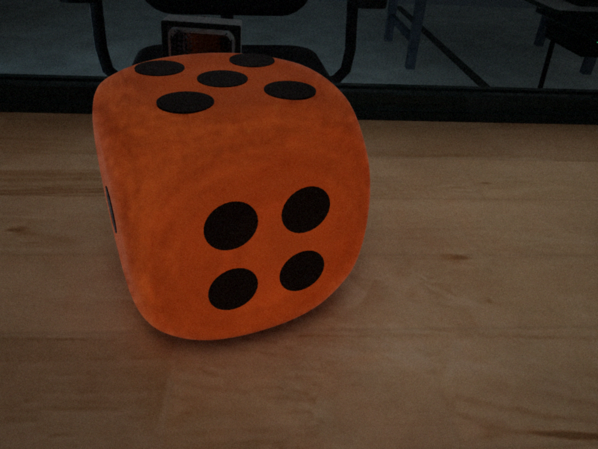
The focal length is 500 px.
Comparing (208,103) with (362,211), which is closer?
(208,103)

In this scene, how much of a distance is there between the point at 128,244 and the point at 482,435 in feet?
0.390

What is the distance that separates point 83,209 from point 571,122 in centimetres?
32.8

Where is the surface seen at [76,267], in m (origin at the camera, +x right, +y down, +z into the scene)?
(-0.091, 0.018, 0.206)

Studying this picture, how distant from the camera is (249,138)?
0.444 feet

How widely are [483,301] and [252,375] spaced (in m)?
0.097

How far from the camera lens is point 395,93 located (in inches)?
13.44

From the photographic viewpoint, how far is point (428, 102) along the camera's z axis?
1.132 feet

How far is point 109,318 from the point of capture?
7.23 inches

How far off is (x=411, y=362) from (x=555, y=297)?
0.246ft

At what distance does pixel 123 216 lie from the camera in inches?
5.50

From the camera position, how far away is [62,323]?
181mm

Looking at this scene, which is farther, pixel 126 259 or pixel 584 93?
pixel 584 93

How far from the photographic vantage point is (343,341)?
0.589 ft

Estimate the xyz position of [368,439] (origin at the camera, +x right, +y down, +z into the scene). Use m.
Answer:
(0.020, 0.063, 0.148)

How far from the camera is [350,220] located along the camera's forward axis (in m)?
0.165

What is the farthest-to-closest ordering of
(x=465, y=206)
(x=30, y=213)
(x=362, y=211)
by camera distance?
1. (x=465, y=206)
2. (x=30, y=213)
3. (x=362, y=211)
